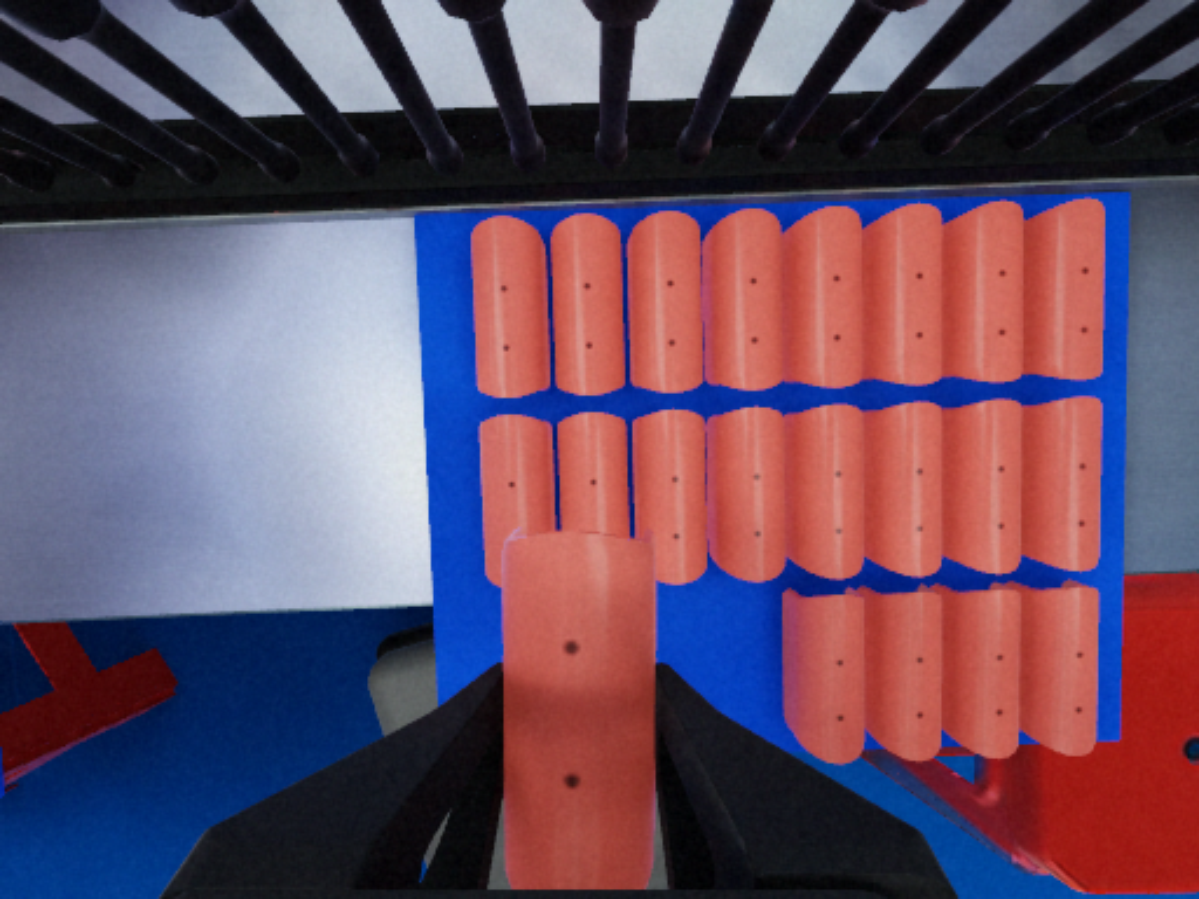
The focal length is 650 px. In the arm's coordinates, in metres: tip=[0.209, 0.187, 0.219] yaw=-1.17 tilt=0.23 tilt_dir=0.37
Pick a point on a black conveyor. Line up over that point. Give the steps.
Black conveyor: at (148, 66)
Where the gripper would land: (588, 547)
Error right in the image ~ -0.146 m
Error up in the image ~ 0.174 m
Image right, in the arm's axes = (cos(yaw), sin(yaw)) = (cos(-1.17), sin(-1.17)) = (0.390, -0.921)
Image up, in the arm's axes = (-sin(yaw), cos(yaw)) = (0.921, 0.390)
Move = error right * image right + error up * image up = -0.146 * (0.390, -0.921) + 0.174 * (0.921, 0.390) = (0.103, 0.202) m
New position = tip + move = (0.209, 0.187) + (0.103, 0.202) = (0.312, 0.389) m
Distance to move = sqrt(0.103**2 + 0.202**2) = 0.227 m
Lined up already (within 0.02 m)? 0.227 >= 0.02, so no
